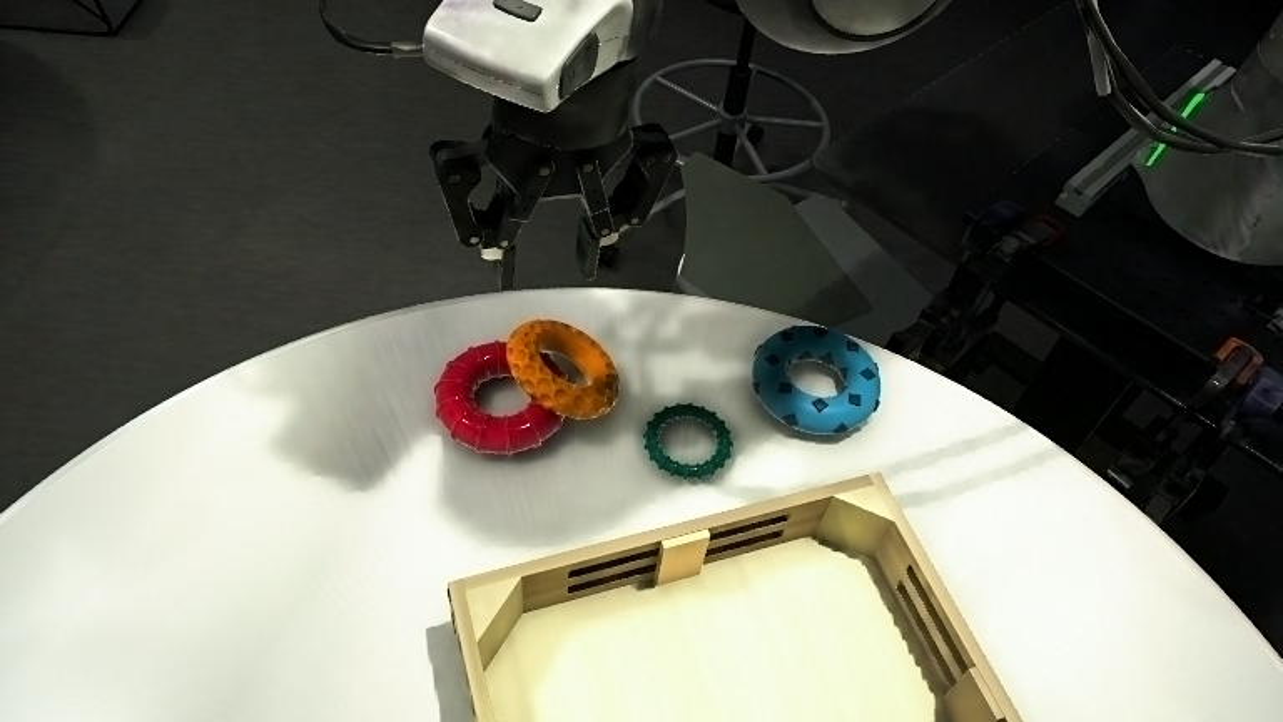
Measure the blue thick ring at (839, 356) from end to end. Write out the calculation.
Real size ≈ 9.5 cm
Edge pixels: (751, 380), (880, 380)
Apparent size = 880 - 751 = 129 px
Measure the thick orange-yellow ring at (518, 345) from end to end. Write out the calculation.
Real size ≈ 8.7 cm
Edge pixels: (514, 330), (611, 407)
Apparent size = √((611 - 514)² + (407 - 330)²) = 124 px
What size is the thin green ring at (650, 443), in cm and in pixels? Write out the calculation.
Real size ≈ 6.3 cm
Edge pixels: (644, 441), (733, 441)
Apparent size = 733 - 644 = 89 px
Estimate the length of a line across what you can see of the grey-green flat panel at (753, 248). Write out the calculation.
Real size ≈ 37.3 cm
Edge pixels: (686, 214), (873, 310)
Apparent size = √((873 - 686)² + (310 - 214)²) = 210 px
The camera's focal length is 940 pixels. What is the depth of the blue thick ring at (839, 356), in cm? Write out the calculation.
Depth = focal length × real size / apparent size = 940 × 9.5 / 129 = 69.2 cm
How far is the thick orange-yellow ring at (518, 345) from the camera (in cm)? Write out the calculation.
Depth = focal length × real size / apparent size = 940 × 8.7 / 124 = 66.0 cm
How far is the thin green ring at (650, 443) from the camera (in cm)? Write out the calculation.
Depth = focal length × real size / apparent size = 940 × 6.3 / 89 = 66.5 cm
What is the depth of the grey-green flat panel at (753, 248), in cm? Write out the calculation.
Depth = focal length × real size / apparent size = 940 × 37.3 / 210 = 167.0 cm
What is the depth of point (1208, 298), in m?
0.799
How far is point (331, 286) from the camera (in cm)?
215.1
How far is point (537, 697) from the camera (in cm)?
54.4
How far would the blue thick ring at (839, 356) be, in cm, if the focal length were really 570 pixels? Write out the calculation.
Depth = focal length × real size / apparent size = 570 × 9.5 / 129 = 42.0 cm
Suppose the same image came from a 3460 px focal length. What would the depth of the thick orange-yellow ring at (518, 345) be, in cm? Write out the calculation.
Depth = focal length × real size / apparent size = 3460 × 8.7 / 124 = 242.8 cm
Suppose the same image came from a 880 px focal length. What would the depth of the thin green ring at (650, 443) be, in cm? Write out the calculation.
Depth = focal length × real size / apparent size = 880 × 6.3 / 89 = 62.3 cm
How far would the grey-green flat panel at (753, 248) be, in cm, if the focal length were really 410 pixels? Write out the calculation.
Depth = focal length × real size / apparent size = 410 × 37.3 / 210 = 72.8 cm
